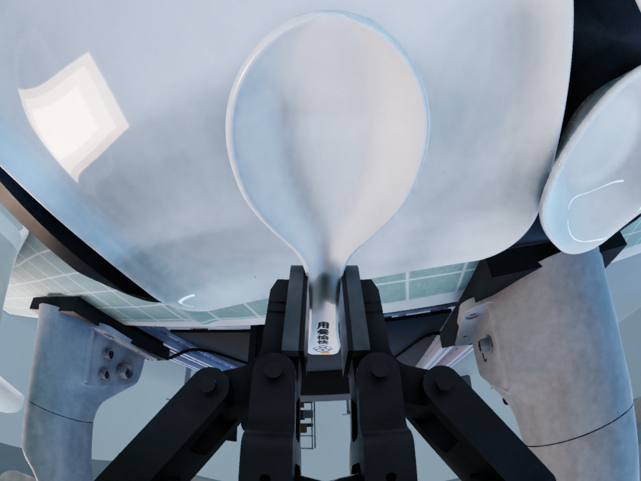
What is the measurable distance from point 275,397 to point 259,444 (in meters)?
0.015

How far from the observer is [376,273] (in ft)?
0.506

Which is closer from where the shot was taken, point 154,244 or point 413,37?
point 413,37

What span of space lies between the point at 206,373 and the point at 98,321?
337mm

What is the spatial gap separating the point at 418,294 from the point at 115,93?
0.846 feet

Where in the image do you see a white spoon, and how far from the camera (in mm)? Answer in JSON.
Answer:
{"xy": [312, 141], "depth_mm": 62}

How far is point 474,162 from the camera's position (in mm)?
105

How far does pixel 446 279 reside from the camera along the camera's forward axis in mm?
221

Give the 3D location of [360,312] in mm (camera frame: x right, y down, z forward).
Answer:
(13, 23, 87)

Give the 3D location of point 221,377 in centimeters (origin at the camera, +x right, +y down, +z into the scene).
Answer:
(-2.7, 3.8, 6.8)

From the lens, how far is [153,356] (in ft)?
1.242

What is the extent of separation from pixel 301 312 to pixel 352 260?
74 millimetres

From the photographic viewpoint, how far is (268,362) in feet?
0.237

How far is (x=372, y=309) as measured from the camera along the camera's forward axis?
0.303ft

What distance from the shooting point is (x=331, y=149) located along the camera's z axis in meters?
0.064

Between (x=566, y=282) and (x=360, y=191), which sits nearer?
(x=360, y=191)

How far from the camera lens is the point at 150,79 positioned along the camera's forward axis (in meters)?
0.073

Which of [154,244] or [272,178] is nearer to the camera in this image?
[272,178]
